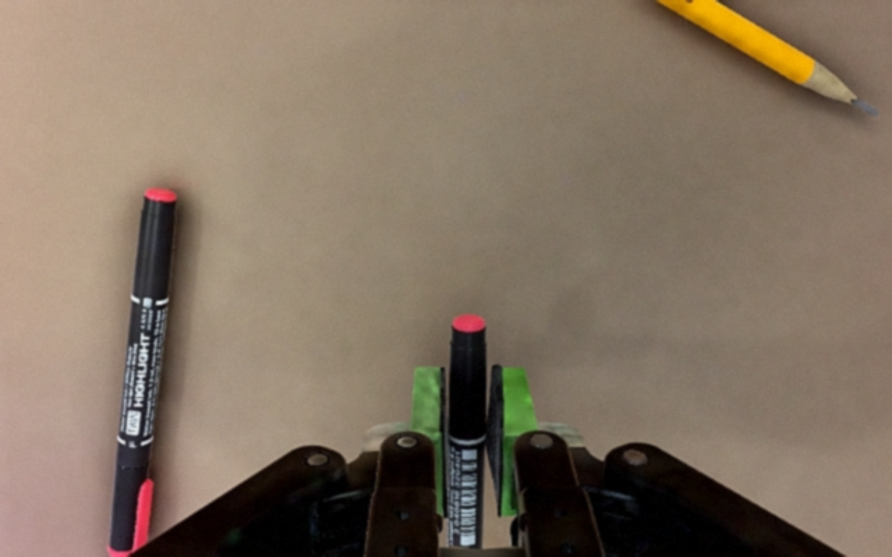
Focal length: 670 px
Compared with the jaws, is the yellow pencil on the left or the right?
Right.
in gripper frame, up/down to the yellow pencil, in mm? Don't use digits.
Up one hundred three millimetres.
Along the approach axis only, how far from the fingertips to the yellow pencil, in mm? Don't use digits.
Twenty-eight millimetres.
